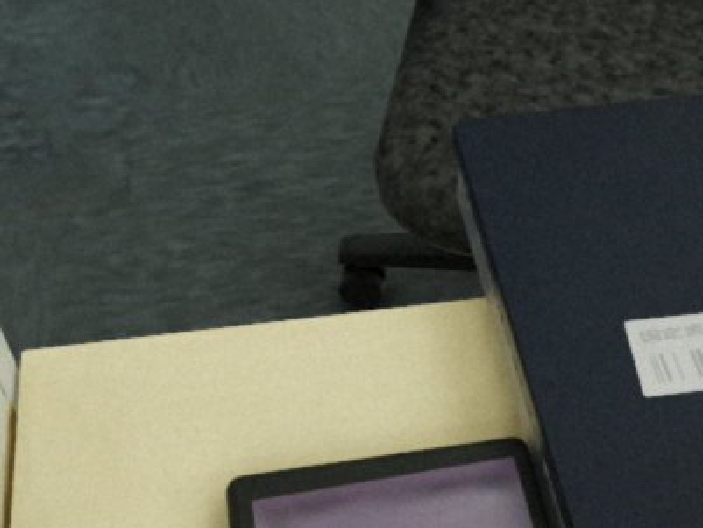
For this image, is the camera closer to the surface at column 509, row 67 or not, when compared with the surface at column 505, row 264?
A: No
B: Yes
A
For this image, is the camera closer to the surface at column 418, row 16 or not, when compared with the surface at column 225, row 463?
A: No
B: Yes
A
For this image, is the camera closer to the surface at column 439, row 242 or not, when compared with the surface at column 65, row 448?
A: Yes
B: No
B
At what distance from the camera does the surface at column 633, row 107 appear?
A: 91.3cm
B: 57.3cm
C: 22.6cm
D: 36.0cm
D
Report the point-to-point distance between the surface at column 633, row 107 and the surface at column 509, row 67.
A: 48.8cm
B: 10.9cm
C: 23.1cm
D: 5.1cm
A
